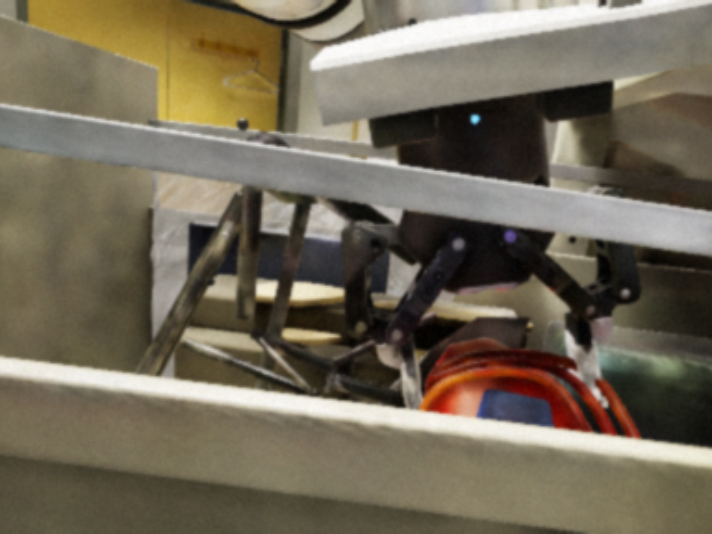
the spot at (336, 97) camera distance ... 0.16 meters.
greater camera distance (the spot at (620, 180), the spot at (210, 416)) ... The spot at (620, 180).
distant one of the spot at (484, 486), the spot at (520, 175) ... The spot at (520, 175).
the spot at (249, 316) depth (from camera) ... 0.32 meters.
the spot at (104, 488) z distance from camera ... 0.16 meters.
